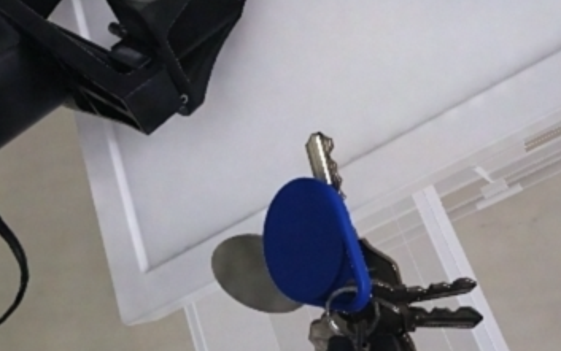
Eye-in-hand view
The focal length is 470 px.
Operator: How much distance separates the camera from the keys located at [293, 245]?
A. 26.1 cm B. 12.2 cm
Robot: B
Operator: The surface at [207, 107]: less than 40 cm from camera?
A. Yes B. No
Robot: A
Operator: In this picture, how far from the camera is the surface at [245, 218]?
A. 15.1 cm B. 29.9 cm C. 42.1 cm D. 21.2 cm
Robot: D
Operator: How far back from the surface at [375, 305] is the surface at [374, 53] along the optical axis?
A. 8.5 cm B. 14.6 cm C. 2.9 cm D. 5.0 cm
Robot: A
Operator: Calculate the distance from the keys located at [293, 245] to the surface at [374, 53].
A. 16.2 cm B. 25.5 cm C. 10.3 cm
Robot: C
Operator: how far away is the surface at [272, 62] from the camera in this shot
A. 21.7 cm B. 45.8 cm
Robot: A
